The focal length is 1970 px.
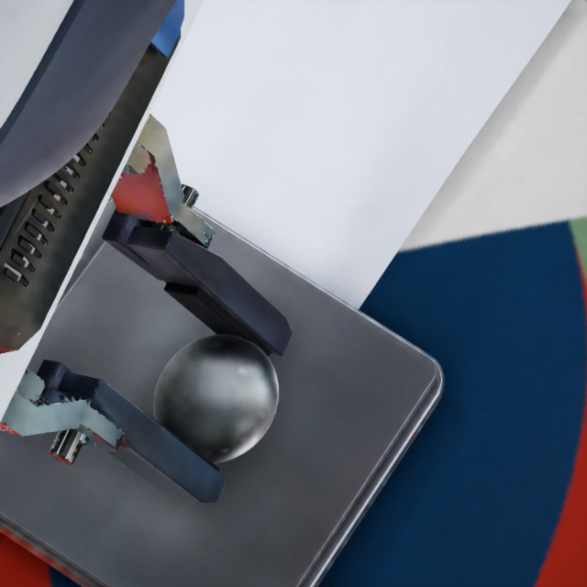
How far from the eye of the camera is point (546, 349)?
564 mm

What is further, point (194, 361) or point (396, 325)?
point (396, 325)

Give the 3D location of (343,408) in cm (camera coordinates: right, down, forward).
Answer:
(1.4, 3.1, 53.8)

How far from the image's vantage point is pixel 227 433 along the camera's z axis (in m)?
0.502

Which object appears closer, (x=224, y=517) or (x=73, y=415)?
(x=73, y=415)

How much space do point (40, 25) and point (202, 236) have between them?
0.267 metres

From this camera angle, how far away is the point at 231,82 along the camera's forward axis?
58.6 cm

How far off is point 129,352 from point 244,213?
60 mm

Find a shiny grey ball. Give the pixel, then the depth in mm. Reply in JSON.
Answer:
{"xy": [216, 413], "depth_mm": 499}

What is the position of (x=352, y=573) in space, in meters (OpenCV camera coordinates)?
(0.016, 0.077, 0.542)

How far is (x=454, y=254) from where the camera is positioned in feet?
1.879

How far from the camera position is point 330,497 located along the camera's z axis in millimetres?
530

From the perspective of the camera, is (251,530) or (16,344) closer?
(16,344)

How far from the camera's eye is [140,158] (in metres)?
0.466

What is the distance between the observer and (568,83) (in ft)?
1.940

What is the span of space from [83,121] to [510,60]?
355mm

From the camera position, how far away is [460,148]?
576 mm

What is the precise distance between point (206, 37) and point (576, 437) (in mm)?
161
